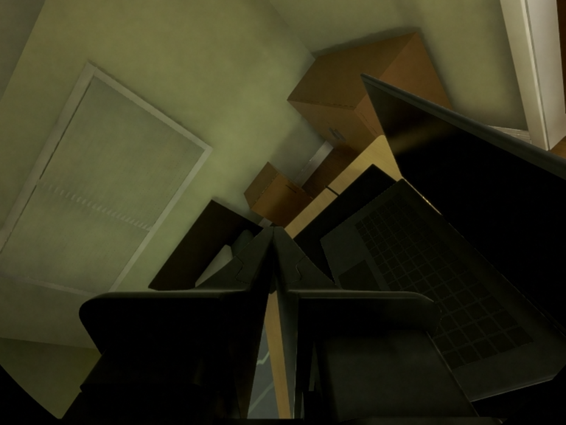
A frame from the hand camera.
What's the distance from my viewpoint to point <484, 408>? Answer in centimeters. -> Maybe 25.7 centimeters.
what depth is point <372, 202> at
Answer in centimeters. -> Point <372, 202> sits about 49.1 centimeters away.
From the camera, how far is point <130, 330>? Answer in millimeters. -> Roughly 47 millimeters.
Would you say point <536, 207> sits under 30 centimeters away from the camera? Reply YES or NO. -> YES
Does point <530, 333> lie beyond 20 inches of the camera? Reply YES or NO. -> NO
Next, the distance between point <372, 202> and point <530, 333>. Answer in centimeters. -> Close to 29.9 centimeters.
